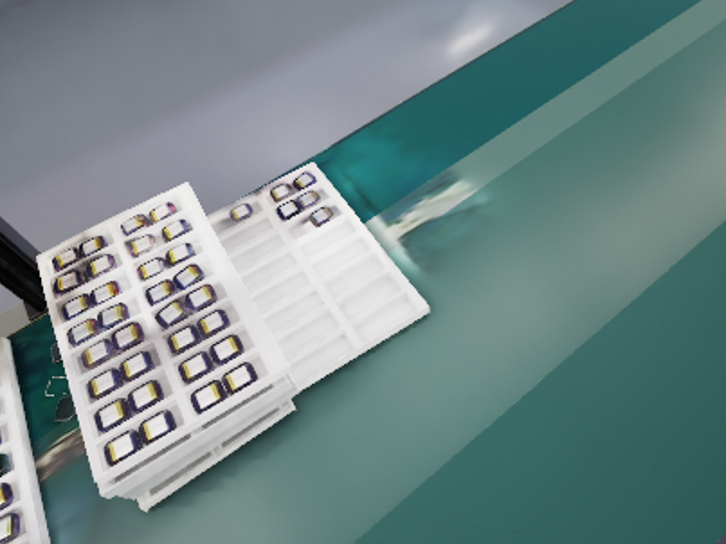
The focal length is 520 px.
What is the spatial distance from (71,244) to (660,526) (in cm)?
102.9

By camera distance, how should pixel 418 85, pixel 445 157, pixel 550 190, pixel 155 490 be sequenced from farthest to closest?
pixel 418 85 > pixel 445 157 > pixel 550 190 > pixel 155 490

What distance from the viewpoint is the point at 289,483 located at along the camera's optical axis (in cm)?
79.0

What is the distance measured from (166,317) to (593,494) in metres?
0.68

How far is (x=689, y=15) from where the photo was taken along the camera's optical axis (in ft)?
4.22

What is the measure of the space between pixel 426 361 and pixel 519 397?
160mm

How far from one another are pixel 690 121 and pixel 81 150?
7.751 ft

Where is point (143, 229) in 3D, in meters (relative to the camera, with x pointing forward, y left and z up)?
(0.937, 0.388, 0.075)

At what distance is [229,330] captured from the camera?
79.6cm

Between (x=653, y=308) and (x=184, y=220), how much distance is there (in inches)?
32.59

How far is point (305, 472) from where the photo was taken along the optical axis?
0.80 meters

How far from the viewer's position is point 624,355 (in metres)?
0.82

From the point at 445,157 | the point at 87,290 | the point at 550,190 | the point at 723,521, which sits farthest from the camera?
the point at 445,157

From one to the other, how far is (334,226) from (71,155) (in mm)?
1868

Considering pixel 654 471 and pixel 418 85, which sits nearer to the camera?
pixel 654 471

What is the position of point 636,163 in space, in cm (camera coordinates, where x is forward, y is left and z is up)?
(104.1, -56.3, 22.4)

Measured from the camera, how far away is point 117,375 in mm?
785

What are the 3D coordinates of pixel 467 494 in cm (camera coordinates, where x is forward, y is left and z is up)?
(74.4, -15.1, -32.0)

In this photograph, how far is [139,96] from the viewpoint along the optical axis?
2553mm

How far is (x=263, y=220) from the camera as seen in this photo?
1079 millimetres

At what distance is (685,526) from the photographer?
2.232 ft

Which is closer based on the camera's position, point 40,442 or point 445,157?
point 40,442
